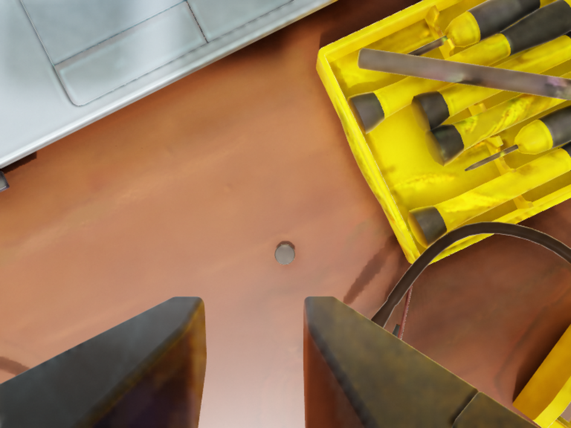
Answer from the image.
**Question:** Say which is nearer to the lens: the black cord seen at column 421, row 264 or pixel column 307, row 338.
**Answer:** Pixel column 307, row 338, by the look of it.

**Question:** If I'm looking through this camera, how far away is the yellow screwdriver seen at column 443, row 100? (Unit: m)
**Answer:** Somewhere near 0.192 meters.

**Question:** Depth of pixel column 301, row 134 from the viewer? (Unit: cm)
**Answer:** I'd say 20.7 centimeters.

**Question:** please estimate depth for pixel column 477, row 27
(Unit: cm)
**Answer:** 19.5 centimeters.

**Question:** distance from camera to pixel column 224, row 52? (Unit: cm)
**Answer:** About 18.4 centimeters.

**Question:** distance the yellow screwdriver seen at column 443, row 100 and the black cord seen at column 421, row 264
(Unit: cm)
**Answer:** It's about 5.4 centimeters.

